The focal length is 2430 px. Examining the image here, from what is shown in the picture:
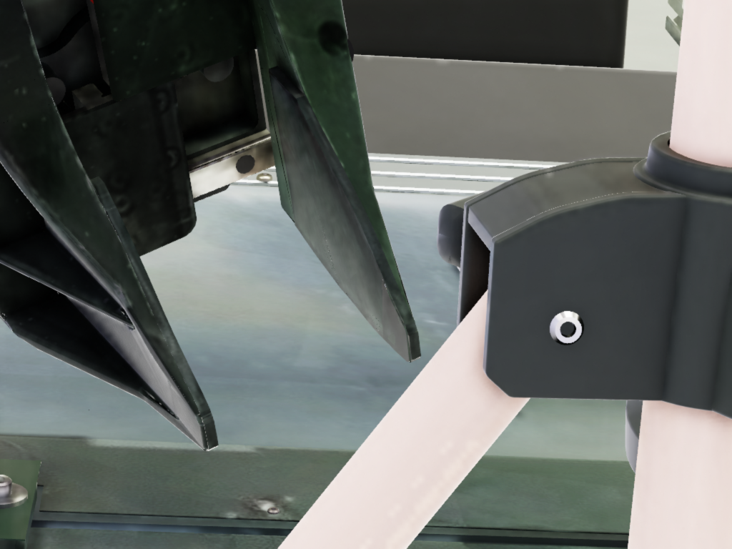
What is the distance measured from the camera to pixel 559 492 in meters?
0.922

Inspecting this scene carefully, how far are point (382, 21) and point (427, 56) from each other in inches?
2.28

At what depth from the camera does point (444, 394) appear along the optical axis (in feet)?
1.001

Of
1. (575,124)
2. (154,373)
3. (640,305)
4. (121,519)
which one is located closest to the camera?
(640,305)

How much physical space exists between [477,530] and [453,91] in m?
1.429

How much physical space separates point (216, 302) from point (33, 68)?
52.9 cm

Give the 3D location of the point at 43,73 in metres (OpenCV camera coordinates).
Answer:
(-0.078, -0.049, 0.586)

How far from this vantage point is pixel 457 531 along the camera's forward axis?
2.896 feet

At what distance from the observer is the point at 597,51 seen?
2441 mm

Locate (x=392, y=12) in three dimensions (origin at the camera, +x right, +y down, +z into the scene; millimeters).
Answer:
(26, -261, 2419)

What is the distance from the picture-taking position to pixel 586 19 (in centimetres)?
243.4

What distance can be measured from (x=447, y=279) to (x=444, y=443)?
0.860 metres

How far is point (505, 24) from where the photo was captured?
2429mm

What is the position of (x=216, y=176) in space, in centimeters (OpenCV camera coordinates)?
(-4.1, -2.7, 66.1)

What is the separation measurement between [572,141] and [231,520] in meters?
1.298

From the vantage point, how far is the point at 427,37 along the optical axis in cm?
242.6

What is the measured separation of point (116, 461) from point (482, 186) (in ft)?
1.510

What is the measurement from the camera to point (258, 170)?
66.8 cm

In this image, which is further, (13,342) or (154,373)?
(13,342)

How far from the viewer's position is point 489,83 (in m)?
2.332

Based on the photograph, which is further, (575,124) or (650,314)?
(575,124)

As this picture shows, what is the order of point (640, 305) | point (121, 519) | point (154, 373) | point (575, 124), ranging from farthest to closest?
point (575, 124) → point (121, 519) → point (154, 373) → point (640, 305)
